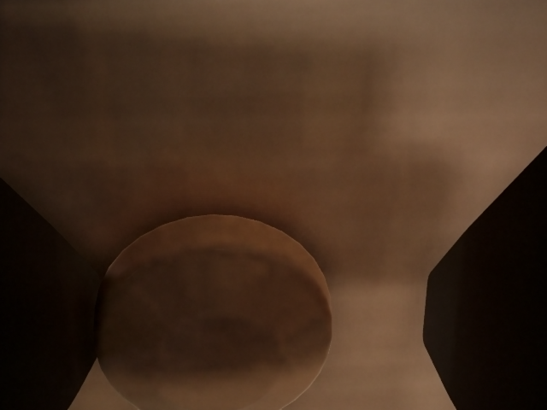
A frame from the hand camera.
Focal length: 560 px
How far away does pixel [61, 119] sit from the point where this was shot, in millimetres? 86 mm.
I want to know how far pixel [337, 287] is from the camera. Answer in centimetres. 10.6 cm.
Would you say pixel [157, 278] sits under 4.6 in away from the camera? Yes.
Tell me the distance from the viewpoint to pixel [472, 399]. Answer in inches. 2.6 in.
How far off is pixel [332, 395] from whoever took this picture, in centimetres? 11.9 cm.
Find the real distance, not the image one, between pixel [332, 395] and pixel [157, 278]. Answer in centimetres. 6.2 cm.
